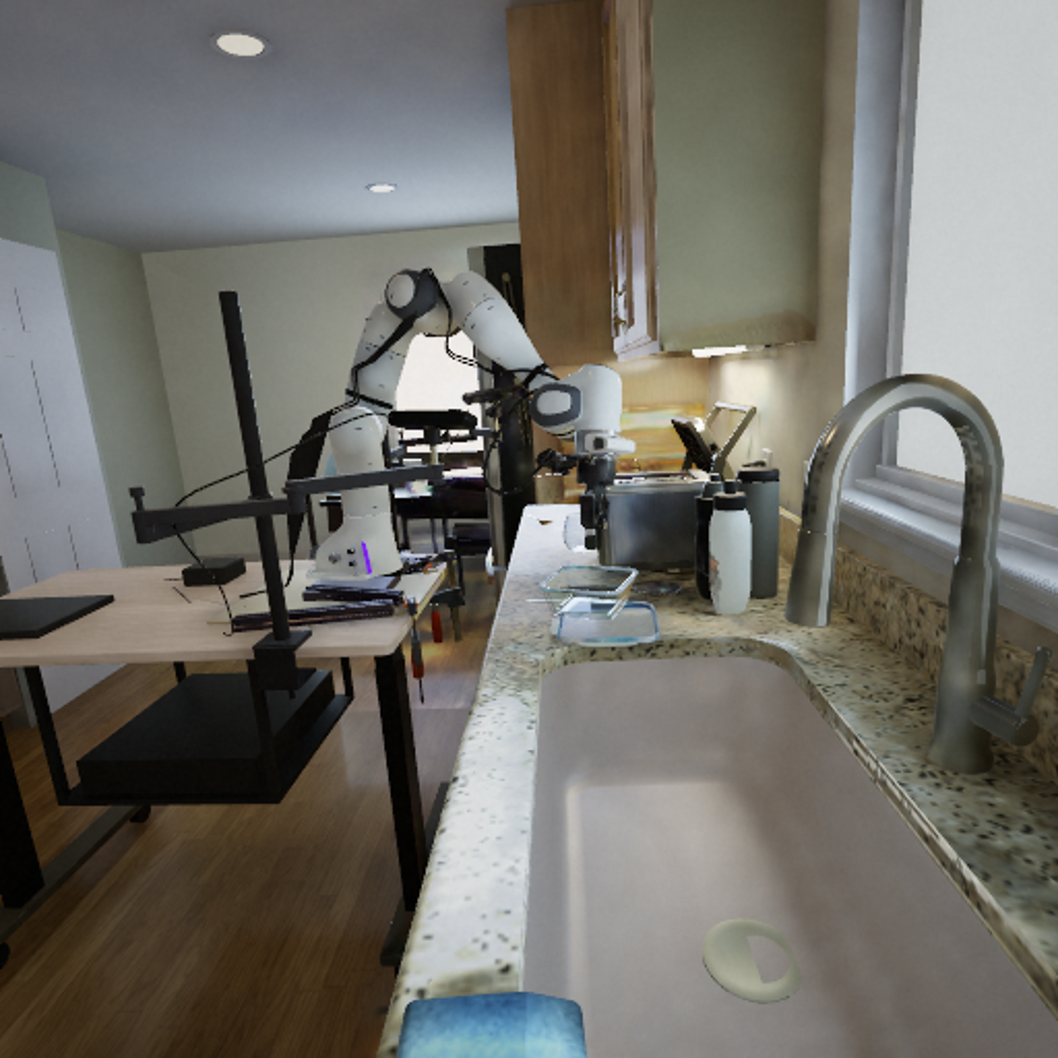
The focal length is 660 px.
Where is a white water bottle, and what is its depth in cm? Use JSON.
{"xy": [734, 575], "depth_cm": 115.2}
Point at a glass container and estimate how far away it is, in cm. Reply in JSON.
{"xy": [612, 581], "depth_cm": 126.3}
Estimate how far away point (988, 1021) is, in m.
0.55
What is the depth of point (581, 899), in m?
0.87
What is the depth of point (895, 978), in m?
0.69
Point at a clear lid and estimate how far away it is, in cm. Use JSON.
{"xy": [581, 631], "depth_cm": 114.5}
